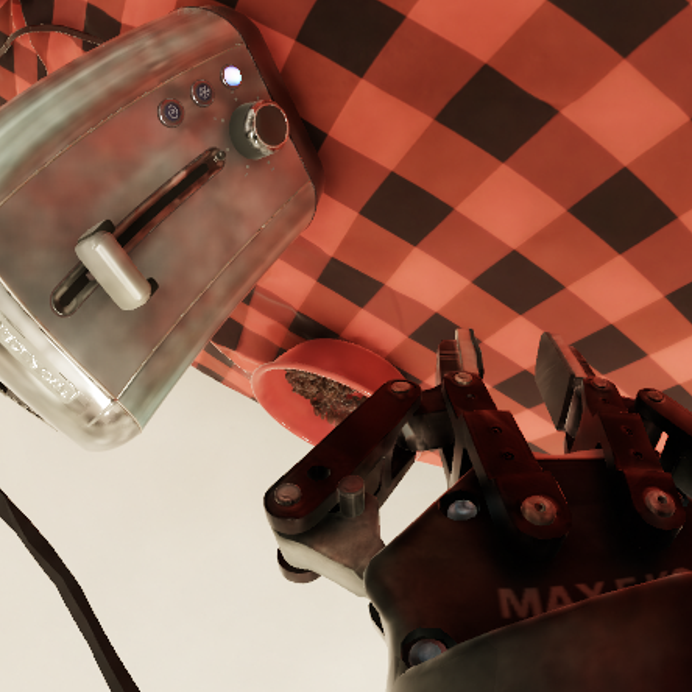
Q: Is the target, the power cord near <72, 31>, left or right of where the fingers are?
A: Left.
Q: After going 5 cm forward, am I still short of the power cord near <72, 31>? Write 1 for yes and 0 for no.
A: 1
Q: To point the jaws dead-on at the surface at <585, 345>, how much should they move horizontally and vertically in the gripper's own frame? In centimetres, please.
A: Right: 7.8 cm; down: 4.3 cm.
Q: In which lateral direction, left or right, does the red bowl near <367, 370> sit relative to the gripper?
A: Left.
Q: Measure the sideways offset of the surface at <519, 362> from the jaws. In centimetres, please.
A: Right: 4.1 cm.
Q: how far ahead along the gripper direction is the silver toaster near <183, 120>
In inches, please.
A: 0.4 in.
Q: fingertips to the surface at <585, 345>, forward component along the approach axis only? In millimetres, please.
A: 98 mm.
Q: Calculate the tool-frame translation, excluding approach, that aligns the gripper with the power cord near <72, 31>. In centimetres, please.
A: Left: 26.5 cm; up: 18.6 cm.
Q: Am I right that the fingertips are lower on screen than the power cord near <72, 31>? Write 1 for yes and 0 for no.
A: 1.
